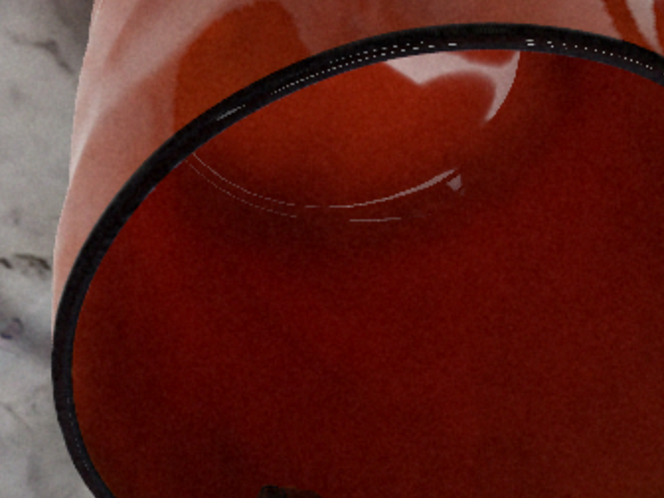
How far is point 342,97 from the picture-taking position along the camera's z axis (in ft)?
0.736

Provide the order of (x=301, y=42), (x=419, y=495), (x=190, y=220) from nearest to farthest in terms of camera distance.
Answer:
(x=301, y=42) < (x=419, y=495) < (x=190, y=220)

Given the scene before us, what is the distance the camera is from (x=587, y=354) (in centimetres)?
20.2

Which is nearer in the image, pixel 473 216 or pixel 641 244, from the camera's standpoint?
pixel 641 244

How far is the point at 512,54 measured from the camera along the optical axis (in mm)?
224

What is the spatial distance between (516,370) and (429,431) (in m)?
0.016

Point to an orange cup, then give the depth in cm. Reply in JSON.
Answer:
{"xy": [491, 368], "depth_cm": 21.1}

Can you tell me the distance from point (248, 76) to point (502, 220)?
0.338 feet

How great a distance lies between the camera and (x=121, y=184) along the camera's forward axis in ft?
0.458

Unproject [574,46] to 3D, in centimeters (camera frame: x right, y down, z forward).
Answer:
(2.4, -2.0, 13.5)

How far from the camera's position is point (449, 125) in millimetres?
231

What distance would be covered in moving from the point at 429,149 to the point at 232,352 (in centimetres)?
5.3

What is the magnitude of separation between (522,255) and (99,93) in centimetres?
8.6

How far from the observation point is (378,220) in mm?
240

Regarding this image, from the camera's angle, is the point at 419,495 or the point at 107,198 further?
the point at 419,495

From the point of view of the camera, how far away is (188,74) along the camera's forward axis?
0.142 metres

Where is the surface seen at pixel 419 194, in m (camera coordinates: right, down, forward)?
(0.015, -0.010, 0.238)

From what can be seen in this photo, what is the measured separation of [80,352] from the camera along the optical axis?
0.544 feet
